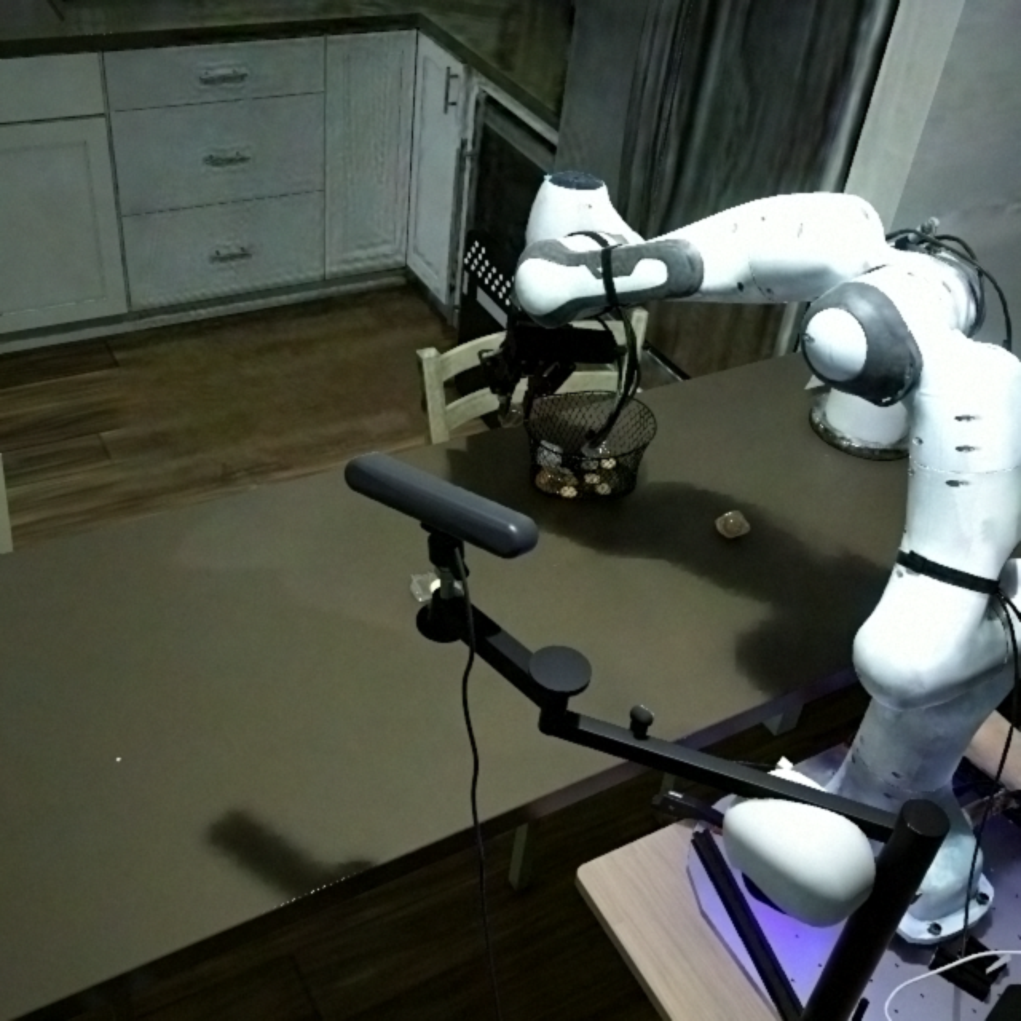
How far should the jaws open to grab the white rounded casing at (816, 890)?
0.11 m.
How wide is the drawer at (222, 74)?
0.16 m.
From this vantage point, how far off is the drawer at (222, 74)?
3.20 m.
The drawer at (222, 74) — how long is it?
0.60 m.
